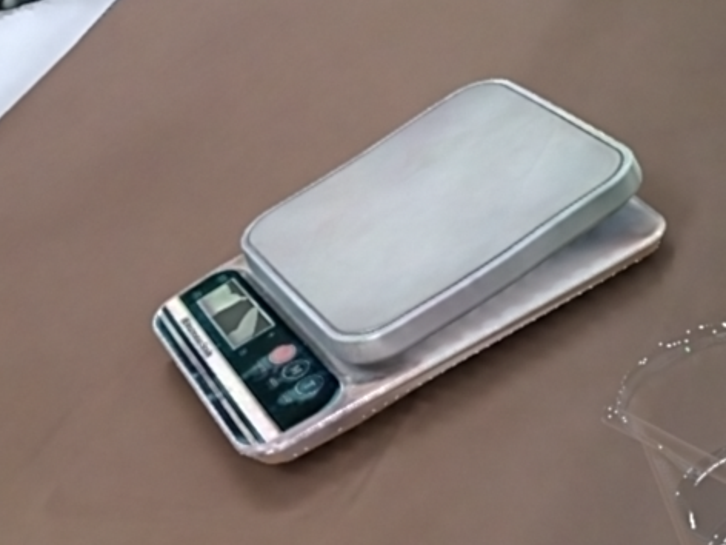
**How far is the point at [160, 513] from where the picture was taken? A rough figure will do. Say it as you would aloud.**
Seventy centimetres

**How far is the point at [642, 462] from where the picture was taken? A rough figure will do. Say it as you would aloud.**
Sixty-two centimetres

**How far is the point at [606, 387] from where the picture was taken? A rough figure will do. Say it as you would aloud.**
Sixty-six centimetres

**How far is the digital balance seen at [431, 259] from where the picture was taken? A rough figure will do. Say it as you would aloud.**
Seventy centimetres

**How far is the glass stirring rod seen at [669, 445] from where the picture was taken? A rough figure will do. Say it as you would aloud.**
Forty-eight centimetres

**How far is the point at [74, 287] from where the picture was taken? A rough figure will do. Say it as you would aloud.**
Eighty-nine centimetres

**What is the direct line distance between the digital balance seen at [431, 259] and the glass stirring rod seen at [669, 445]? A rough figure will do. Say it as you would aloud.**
Twenty-four centimetres

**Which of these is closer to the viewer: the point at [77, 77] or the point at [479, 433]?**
The point at [479, 433]

